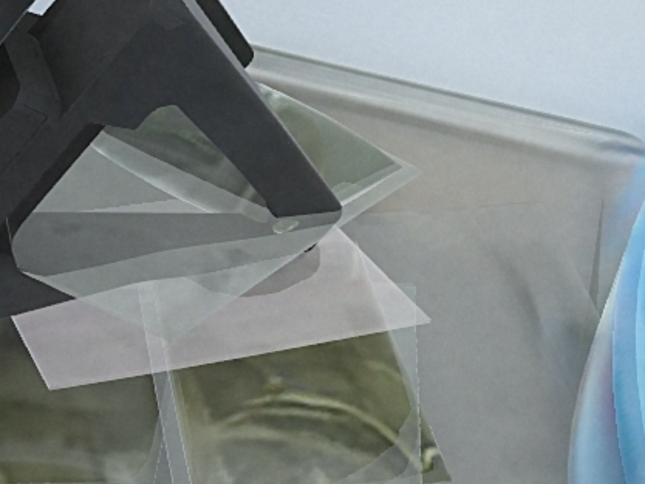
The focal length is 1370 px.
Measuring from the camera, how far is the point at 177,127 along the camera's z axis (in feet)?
0.830

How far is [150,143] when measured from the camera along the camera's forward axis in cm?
25.1

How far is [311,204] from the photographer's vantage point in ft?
0.793

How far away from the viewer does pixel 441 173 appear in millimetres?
314

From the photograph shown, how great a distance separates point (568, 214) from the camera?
1.010 ft

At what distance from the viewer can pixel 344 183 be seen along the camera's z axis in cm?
25.5

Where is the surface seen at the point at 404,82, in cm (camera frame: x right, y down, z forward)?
(2.0, -3.8, 33.0)

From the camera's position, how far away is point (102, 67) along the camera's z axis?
18.3 cm

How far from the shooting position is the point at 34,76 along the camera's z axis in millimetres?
188

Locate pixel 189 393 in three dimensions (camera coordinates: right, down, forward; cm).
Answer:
(-2.2, 2.5, 23.0)

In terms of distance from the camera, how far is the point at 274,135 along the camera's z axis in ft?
0.730
